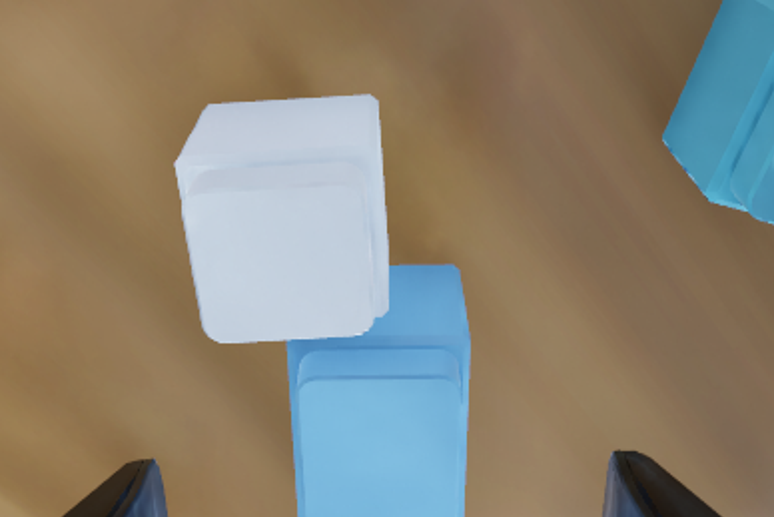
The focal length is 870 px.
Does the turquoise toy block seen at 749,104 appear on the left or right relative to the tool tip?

Right

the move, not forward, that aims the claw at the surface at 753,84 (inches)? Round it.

Right: 1 inch / up: 2 inches

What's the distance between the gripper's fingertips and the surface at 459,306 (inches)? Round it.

1 inch

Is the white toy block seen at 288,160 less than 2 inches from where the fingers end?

Yes

